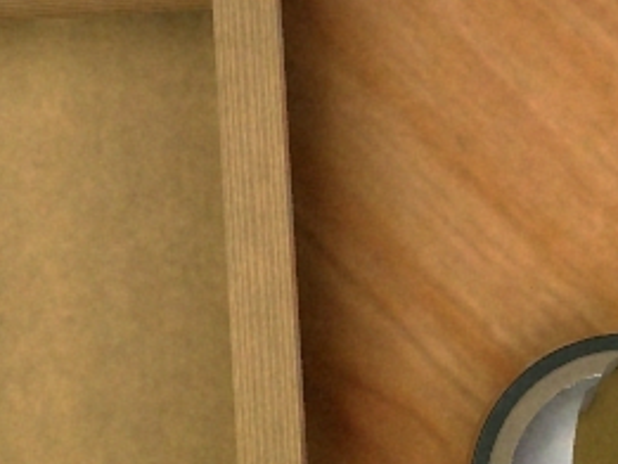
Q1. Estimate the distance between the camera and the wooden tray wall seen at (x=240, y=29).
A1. Approximately 0.23 m.

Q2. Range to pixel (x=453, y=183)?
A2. Around 0.25 m.

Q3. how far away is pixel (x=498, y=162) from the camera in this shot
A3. Its depth is about 0.25 m.

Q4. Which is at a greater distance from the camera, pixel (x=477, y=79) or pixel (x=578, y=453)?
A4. Pixel (x=477, y=79) is further away.

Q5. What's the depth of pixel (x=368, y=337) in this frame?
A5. 0.25 m, roughly.

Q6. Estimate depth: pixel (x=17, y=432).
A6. 0.24 m, roughly.

